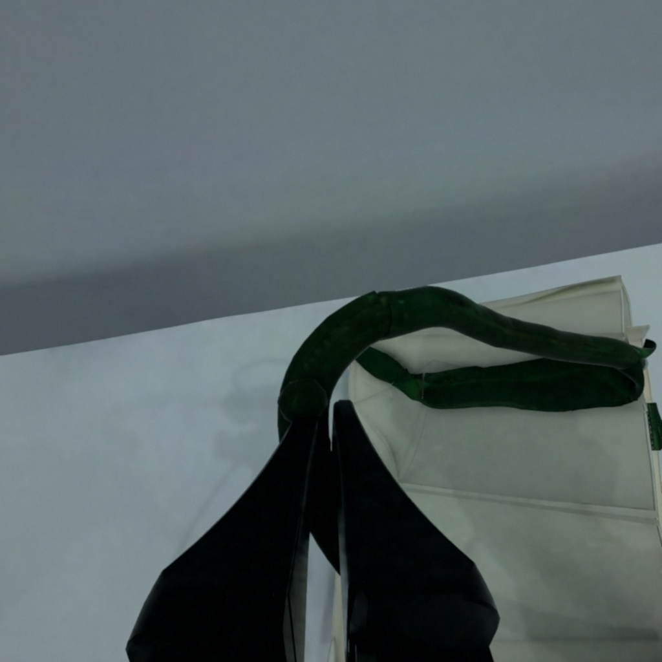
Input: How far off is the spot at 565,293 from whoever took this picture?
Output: 22.5 centimetres
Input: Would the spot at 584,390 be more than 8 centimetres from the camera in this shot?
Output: yes
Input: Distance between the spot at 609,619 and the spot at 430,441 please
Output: 12.5 centimetres
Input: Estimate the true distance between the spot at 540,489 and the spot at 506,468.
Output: 2.1 centimetres
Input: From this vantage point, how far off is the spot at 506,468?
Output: 20.8 centimetres
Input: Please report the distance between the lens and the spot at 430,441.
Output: 25.8 centimetres
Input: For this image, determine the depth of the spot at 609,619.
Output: 16.4 centimetres
